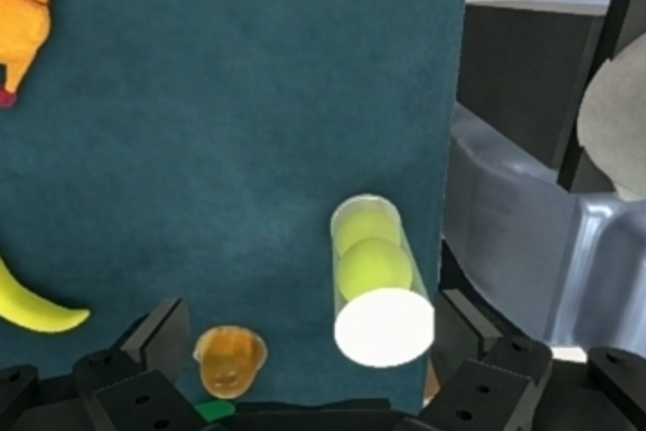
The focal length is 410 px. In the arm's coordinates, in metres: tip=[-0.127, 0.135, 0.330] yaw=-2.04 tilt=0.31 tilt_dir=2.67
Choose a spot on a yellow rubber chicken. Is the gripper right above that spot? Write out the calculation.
Yellow rubber chicken: at (20, 13)
Where the gripper would land: (305, 115)
Offset right in the image ≈ -0.215 m
Offset up in the image ≈ 0.094 m
Image right, in the arm's axes = (cos(yaw), sin(yaw)) = (cos(-2.04), sin(-2.04)) = (-0.452, -0.892)
Image up, in the arm's axes = (-sin(yaw), cos(yaw)) = (0.892, -0.452)
Move = offset right × image right + offset up × image up = -0.215 × (-0.452, -0.892) + 0.094 × (0.892, -0.452) = (0.181, 0.149) m
New position = tip + move = (-0.127, 0.135) + (0.181, 0.149) = (0.054, 0.284) m
Distance to move = √(0.181² + 0.149²) = 0.234 m
Lined up (within 0.02 m)? 0.234 ≥ 0.02, so no
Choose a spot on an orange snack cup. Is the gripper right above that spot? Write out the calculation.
Orange snack cup: at (221, 377)
Where the gripper would land: (305, 115)
Offset right in the image ≈ -0.106 m
Offset up in the image ≈ -0.284 m
Image right, in the arm's axes = (cos(yaw), sin(yaw)) = (cos(-2.04), sin(-2.04)) = (-0.452, -0.892)
Image up, in the arm's axes = (-sin(yaw), cos(yaw)) = (0.892, -0.452)
Move = offset right × image right + offset up × image up = -0.106 × (-0.452, -0.892) + (-0.284) × (0.892, -0.452) = (-0.205, 0.223) m
New position = tip + move = (-0.127, 0.135) + (-0.205, 0.223) = (-0.332, 0.358) m
Distance to move = √((-0.205)² + 0.223²) = 0.303 m
Lined up (within 0.02 m)? 0.303 ≥ 0.02, so no
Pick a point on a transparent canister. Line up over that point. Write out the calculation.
Transparent canister: at (370, 256)
Where the gripper would land: (305, 115)
Offset right in the image ≈ 0.046 m
Offset up in the image ≈ -0.078 m
Image right, in the arm's axes = (cos(yaw), sin(yaw)) = (cos(-2.04), sin(-2.04)) = (-0.452, -0.892)
Image up, in the arm's axes = (-sin(yaw), cos(yaw)) = (0.892, -0.452)
Move = offset right × image right + offset up × image up = 0.046 × (-0.452, -0.892) + (-0.078) × (0.892, -0.452) = (-0.090, -0.006) m
New position = tip + move = (-0.127, 0.135) + (-0.090, -0.006) = (-0.217, 0.129) m
Distance to move = √((-0.090)² + (-0.006)²) = 0.090 m
Already lined up (within 0.02 m)? 0.090 ≥ 0.02, so no
